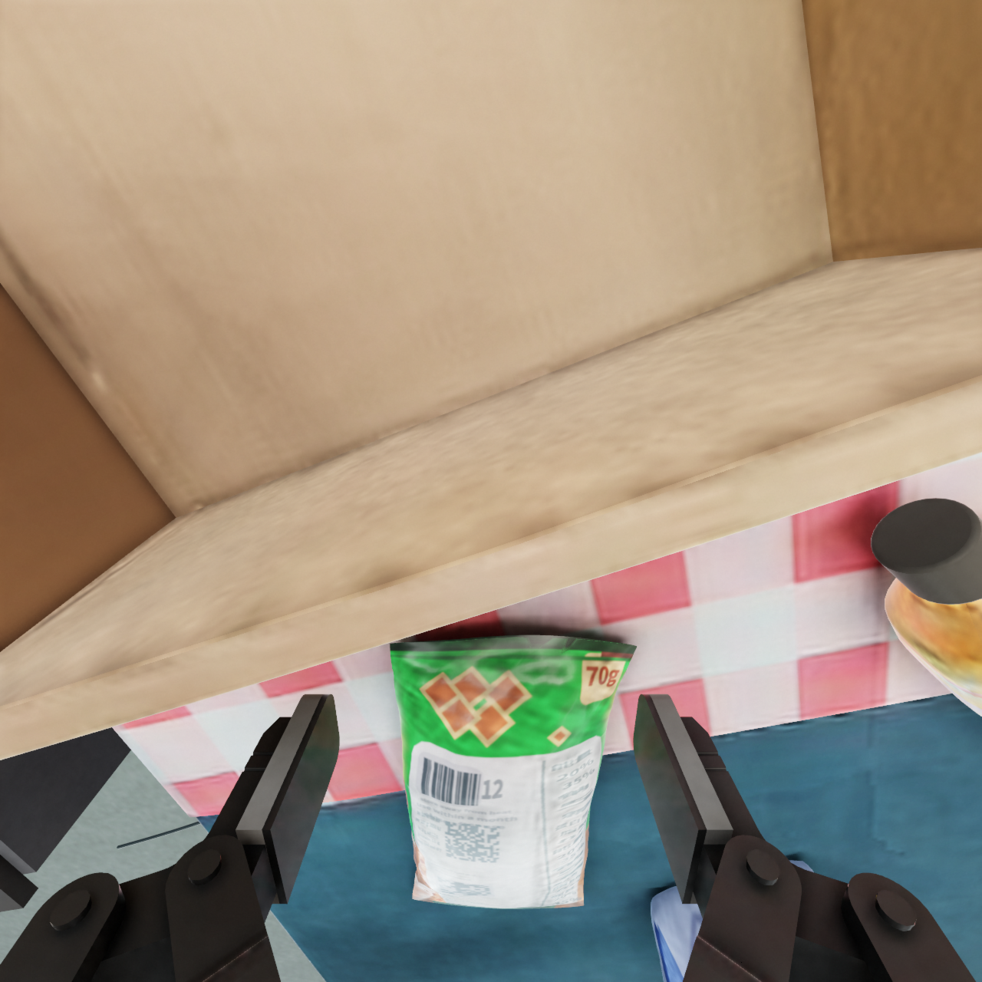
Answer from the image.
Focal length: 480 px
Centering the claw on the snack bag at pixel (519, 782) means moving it 1 centimetre right and 8 centimetres down.
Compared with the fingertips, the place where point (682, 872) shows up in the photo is lower.
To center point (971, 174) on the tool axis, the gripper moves 10 centimetres right and 13 centimetres up.
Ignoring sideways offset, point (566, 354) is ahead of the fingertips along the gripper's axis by 6 centimetres.
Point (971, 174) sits 17 centimetres from the gripper's fingertips.
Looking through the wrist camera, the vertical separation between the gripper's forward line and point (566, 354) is 9 centimetres up.
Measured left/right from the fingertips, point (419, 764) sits 3 centimetres left.
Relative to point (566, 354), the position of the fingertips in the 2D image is lower.
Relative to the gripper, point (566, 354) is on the right.
